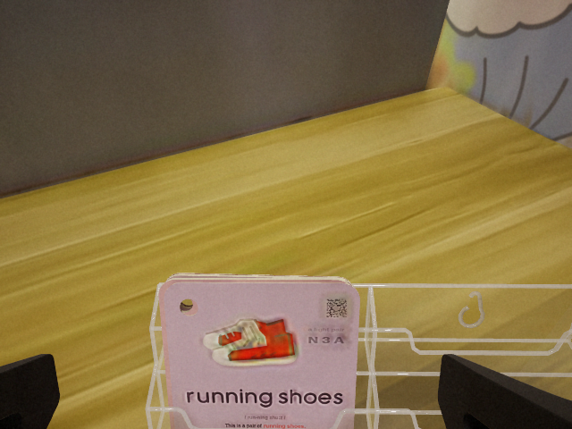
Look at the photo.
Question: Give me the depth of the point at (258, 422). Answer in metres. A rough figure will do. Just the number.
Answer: 0.18

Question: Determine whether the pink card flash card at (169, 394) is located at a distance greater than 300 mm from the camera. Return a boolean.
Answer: false

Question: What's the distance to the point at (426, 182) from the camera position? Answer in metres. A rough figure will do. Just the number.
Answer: 0.40

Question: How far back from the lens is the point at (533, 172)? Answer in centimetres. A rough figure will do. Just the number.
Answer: 41

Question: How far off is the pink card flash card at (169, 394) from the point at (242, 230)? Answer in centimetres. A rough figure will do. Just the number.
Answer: 19

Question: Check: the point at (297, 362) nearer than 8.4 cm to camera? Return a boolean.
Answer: false

